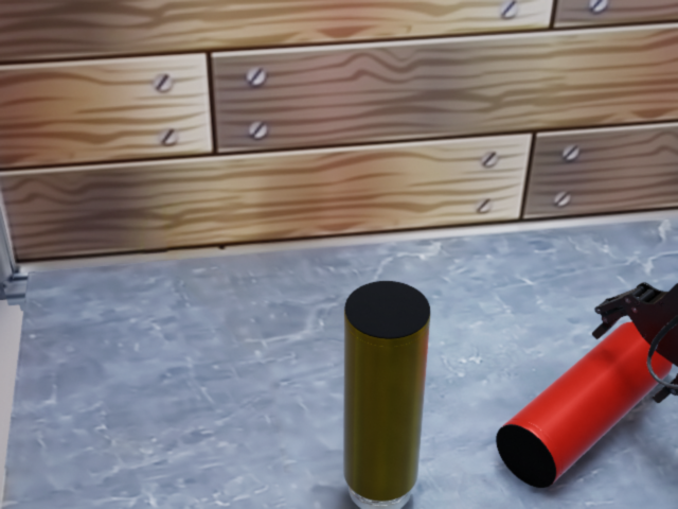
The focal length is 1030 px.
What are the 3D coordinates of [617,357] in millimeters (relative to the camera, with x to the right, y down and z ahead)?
(261, 97, 962)

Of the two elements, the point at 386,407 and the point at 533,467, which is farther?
the point at 533,467

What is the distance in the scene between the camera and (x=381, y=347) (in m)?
0.762

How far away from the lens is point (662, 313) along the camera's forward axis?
2.871 feet

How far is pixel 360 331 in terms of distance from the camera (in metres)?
0.762

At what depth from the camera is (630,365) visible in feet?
3.148

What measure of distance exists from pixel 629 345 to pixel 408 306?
11.78 inches

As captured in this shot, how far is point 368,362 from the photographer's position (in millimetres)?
776

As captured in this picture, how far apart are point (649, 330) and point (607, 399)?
0.080 m

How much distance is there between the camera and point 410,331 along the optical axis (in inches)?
29.95

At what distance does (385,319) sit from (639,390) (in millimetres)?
321

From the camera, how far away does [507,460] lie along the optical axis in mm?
932

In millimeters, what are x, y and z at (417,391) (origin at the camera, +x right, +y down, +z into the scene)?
(62, 108, 809)

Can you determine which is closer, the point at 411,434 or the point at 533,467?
the point at 411,434

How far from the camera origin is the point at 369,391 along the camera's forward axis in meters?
0.795

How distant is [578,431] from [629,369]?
0.092m

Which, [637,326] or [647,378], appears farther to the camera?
[647,378]

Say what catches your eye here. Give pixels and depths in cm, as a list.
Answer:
- olive-yellow thermos (384,380): 78.3 cm
- red thermos bottle (577,395): 92.5 cm
